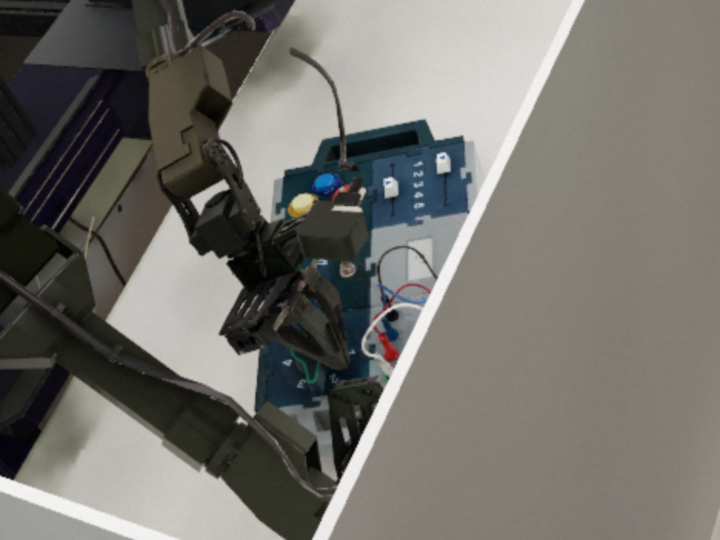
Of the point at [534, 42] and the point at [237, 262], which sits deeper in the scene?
The point at [534, 42]
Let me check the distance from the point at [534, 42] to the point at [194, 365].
Roughly 0.57 meters
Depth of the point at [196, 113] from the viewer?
Roughly 0.99 meters
